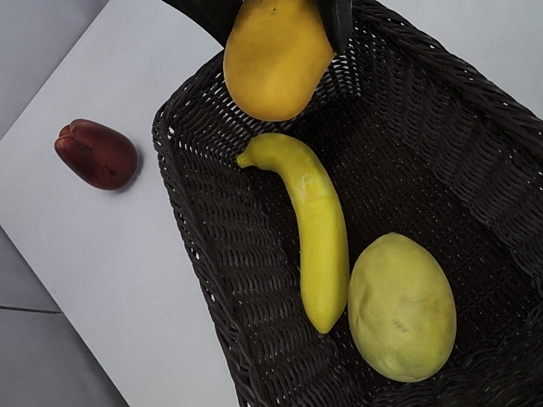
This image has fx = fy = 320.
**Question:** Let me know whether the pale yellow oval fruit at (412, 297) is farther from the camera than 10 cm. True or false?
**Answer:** True

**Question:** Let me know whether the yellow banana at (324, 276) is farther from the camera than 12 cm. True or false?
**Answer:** True

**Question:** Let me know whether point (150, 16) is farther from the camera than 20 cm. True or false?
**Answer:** True

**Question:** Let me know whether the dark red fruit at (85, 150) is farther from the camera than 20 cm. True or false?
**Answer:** True

